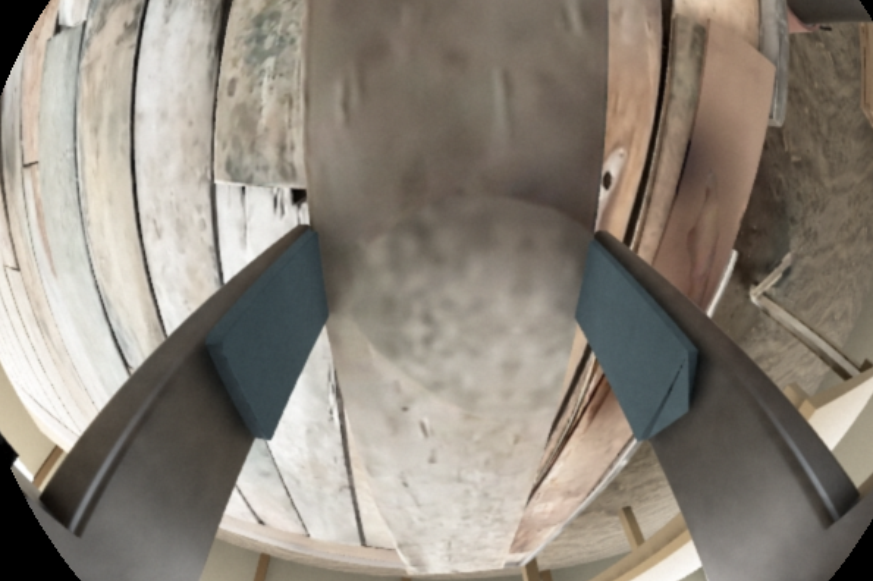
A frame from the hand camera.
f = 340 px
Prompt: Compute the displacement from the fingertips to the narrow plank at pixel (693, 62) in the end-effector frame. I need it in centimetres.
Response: Right: 13.9 centimetres, up: 8.3 centimetres, forward: 9.8 centimetres

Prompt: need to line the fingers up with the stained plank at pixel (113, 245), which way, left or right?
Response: Left

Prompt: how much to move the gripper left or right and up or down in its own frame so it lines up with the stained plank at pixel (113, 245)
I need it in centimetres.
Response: Left: 25.3 centimetres, down: 1.9 centimetres

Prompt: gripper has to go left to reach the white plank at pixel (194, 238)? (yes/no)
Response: Yes

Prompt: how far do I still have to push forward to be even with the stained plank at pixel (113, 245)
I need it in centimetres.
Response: 8.4 centimetres

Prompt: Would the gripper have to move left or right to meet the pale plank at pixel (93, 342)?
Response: Left

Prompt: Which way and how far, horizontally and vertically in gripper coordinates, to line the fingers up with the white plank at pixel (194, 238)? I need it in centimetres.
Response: Left: 16.3 centimetres, down: 2.2 centimetres

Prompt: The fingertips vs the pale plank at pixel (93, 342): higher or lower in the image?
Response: Higher

